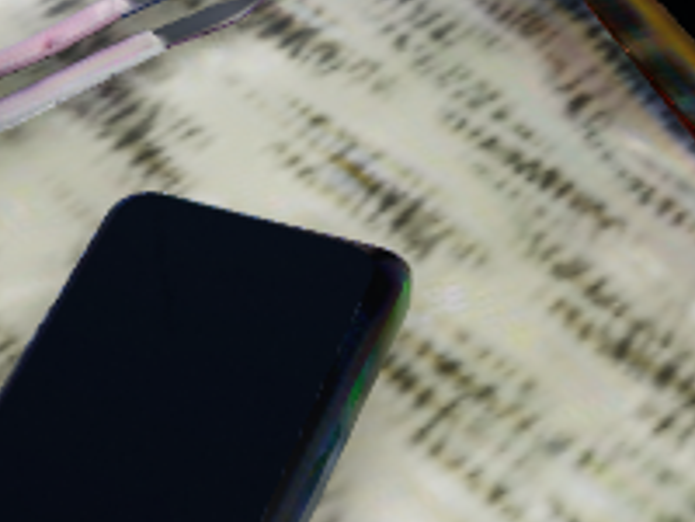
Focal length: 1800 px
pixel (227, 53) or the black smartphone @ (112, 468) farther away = Pixel (227, 53)
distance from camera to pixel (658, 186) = 431 millimeters
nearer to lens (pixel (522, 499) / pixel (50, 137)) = Pixel (522, 499)
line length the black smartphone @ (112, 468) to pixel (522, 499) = 84 millimeters
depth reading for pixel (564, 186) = 431 millimeters
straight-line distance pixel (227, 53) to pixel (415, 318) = 97 millimeters
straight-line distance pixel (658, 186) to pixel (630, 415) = 69 millimeters
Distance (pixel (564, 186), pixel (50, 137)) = 125 millimeters
